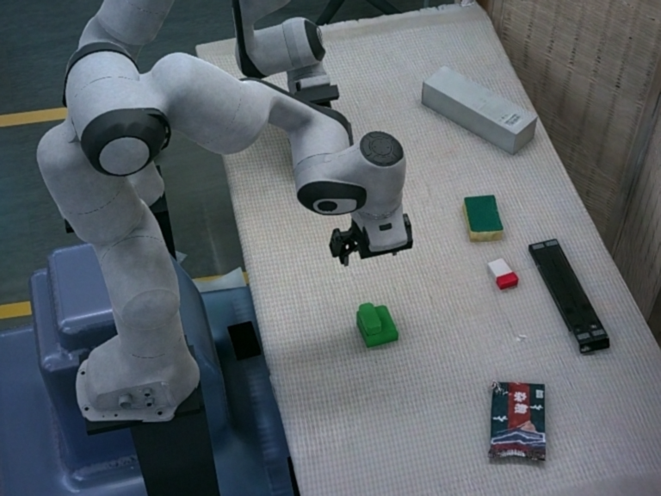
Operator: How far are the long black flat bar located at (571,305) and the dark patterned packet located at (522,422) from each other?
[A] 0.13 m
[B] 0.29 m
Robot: [B]
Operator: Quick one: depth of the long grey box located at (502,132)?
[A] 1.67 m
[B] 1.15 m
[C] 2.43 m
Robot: [C]
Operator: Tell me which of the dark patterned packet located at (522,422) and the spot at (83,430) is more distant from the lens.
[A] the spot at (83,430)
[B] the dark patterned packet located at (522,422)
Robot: [A]
